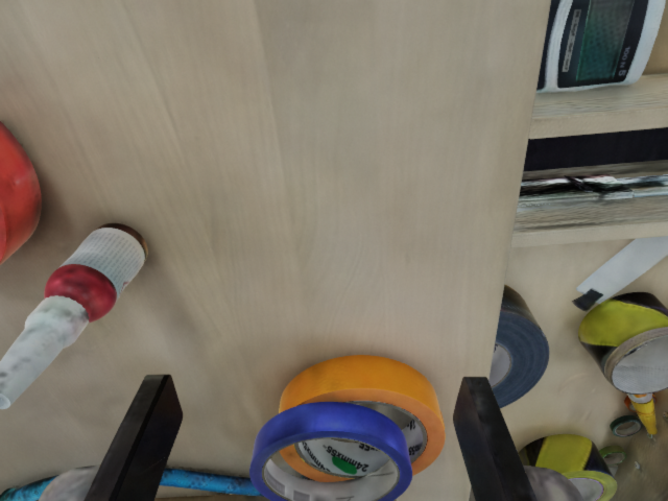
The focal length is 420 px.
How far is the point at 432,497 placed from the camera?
343mm

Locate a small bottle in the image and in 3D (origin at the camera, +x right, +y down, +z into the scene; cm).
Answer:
(93, 276), at (-9.7, 1.0, 16.9)

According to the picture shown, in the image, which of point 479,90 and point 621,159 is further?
point 621,159

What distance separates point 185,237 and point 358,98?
0.347 feet

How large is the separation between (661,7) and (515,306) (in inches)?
9.44

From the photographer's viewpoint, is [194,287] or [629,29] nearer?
[194,287]

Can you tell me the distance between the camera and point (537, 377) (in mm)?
420

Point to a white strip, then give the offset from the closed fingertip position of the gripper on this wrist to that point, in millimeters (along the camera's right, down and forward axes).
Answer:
(606, 283), offset (274, -4, 274)

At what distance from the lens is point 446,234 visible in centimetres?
20.5

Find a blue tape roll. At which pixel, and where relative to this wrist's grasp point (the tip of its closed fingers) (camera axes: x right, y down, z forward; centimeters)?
(264, 478), offset (-3.6, 10.0, 11.2)

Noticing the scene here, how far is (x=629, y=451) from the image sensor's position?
56.2 cm

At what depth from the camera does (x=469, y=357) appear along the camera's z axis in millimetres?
253

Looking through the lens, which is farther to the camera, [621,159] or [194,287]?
[621,159]

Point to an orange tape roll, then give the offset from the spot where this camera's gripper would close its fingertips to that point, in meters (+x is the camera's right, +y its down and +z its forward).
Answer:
(405, 387), offset (0.046, 0.042, 0.099)

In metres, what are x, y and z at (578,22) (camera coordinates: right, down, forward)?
(0.152, -0.142, 0.261)

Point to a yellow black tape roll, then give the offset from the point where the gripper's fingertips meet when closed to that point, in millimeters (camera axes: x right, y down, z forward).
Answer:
[622,340], offset (274, 48, 252)

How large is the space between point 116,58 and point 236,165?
0.059 m

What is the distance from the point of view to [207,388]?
0.268 meters

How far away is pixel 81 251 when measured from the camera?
0.591 ft

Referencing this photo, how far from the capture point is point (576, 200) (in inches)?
12.29

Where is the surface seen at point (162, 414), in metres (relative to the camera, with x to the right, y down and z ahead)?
(-0.048, 0.046, 0.116)

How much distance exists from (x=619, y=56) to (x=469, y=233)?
0.180 metres
